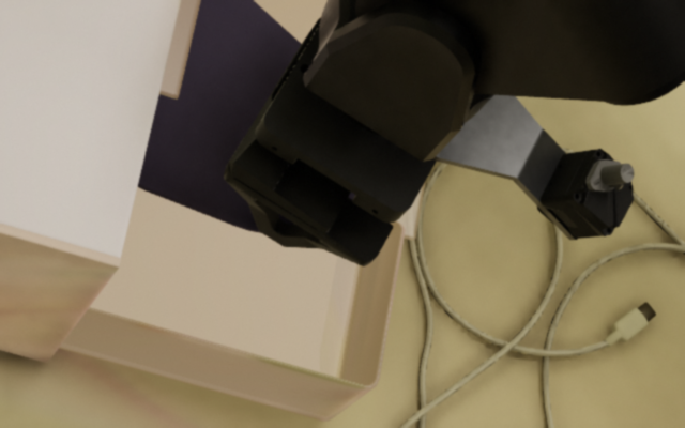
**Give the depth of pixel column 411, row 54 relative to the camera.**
Approximately 67.8 centimetres.

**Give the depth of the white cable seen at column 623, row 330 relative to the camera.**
Approximately 94.4 centimetres.

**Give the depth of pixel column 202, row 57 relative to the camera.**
Approximately 85.9 centimetres.

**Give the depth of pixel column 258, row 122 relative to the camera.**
Approximately 76.8 centimetres.

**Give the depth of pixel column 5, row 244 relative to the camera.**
Approximately 73.2 centimetres.

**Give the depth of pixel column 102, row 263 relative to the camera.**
Approximately 73.3 centimetres.

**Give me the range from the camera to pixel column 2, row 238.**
Approximately 72.7 centimetres.

